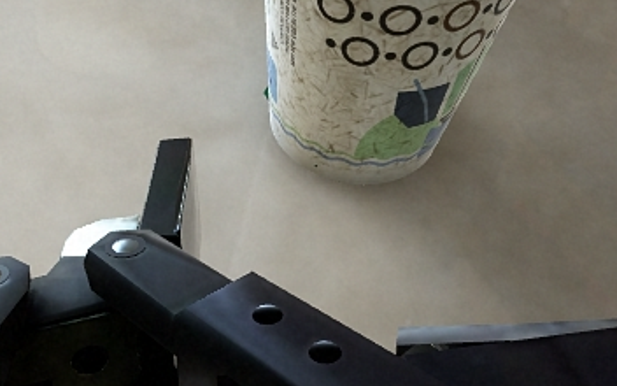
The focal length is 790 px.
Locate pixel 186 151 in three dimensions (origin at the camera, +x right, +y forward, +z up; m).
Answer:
(-0.022, 0.143, 0.008)

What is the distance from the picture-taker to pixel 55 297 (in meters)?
0.11

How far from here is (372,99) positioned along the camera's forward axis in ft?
0.73

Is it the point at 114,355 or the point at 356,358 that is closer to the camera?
the point at 356,358

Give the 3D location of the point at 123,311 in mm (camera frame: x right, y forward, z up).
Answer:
(-24, 104, -16)

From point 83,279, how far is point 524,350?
60 mm

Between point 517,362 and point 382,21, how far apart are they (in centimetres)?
12.0

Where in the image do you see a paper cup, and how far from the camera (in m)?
(365,93), 0.220 m

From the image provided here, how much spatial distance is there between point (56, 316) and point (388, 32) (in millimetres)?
124

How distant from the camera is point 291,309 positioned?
0.09 m

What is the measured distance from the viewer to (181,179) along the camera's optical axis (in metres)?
0.13

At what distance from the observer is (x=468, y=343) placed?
10.4 cm

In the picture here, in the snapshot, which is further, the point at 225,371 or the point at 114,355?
the point at 114,355

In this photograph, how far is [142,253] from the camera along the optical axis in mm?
109

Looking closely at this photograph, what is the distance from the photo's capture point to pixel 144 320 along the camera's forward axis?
0.10m

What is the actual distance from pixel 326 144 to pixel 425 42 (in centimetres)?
5.1

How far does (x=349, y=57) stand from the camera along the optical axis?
21.0 cm
